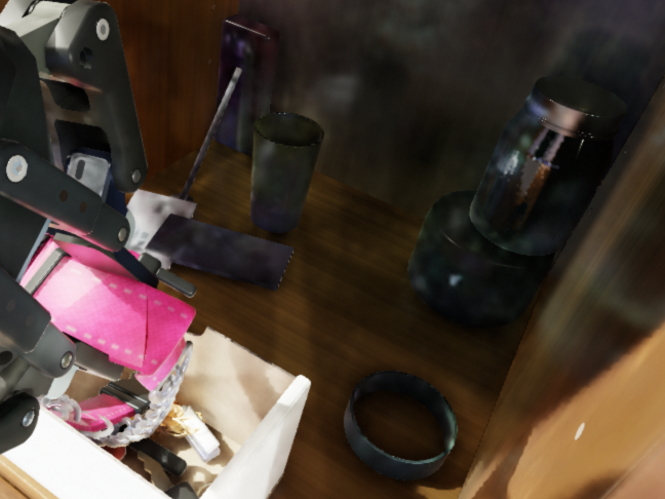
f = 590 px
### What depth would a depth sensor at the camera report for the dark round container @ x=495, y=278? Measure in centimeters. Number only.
41.6

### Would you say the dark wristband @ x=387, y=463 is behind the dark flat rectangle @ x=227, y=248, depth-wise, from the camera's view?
no

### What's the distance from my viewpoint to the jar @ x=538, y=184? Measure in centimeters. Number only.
38.6

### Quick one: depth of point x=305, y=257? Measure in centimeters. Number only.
47.6

